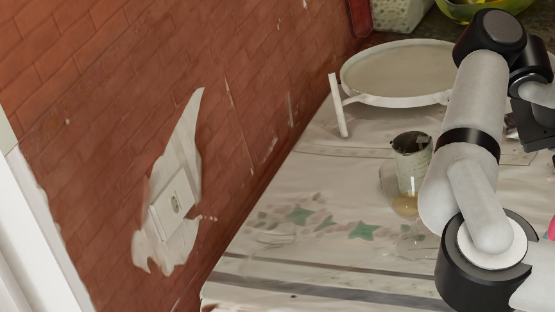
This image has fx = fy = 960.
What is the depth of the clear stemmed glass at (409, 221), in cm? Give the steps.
Real size ≈ 18.7 cm
Opposite edges: (402, 153), (414, 259)
Apparent size = √((414 − 402)² + (259 − 153)²) = 107 px
Depth = focal length × real size / apparent size = 960 × 18.7 / 107 = 167.8 cm
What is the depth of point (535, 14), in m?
2.192
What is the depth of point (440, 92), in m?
1.936
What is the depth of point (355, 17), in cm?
224.9
